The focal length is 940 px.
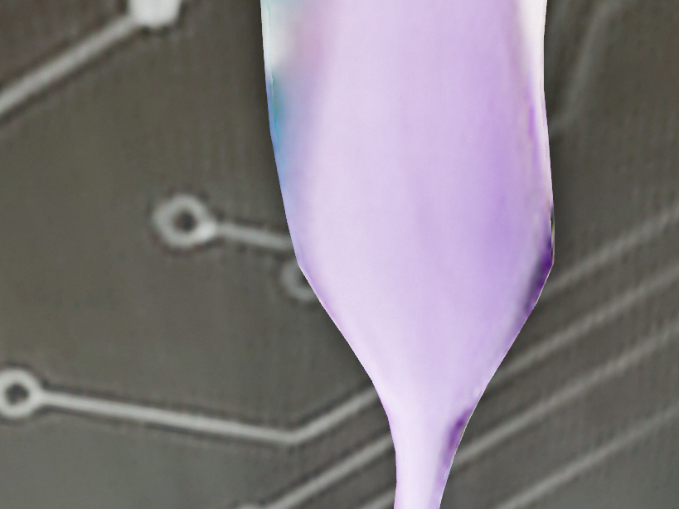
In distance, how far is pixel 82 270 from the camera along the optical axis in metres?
0.069

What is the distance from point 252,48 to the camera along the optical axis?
0.216 ft

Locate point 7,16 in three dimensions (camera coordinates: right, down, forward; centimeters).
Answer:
(-2.2, -1.6, 6.4)

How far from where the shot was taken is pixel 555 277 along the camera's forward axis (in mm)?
73

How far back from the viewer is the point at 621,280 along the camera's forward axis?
0.073 metres

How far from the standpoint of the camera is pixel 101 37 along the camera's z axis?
0.212ft

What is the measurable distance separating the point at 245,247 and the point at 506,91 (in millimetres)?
27

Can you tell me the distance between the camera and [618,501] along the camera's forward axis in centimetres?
7.9

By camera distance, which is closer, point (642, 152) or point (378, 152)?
point (378, 152)

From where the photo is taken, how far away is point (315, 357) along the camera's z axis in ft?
0.238

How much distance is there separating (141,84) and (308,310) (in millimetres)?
20

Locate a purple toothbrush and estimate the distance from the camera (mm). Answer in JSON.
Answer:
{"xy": [464, 194], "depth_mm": 51}

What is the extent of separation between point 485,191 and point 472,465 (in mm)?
33

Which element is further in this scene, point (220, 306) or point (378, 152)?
point (220, 306)

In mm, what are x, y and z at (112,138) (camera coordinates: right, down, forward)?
(-16, -8, 67)

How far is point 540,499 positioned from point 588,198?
0.084ft

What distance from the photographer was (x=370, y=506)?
7.7 cm

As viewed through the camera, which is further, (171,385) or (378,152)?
(171,385)
